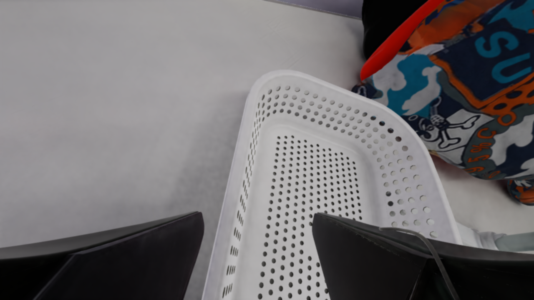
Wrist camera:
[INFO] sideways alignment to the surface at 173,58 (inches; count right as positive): -5
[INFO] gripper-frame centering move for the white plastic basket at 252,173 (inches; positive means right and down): -1, 3
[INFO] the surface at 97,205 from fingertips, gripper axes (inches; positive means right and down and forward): -6, 3, 3
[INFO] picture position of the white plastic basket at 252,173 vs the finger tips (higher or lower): higher
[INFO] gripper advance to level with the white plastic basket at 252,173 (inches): 5
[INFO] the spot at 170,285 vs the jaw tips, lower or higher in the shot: lower
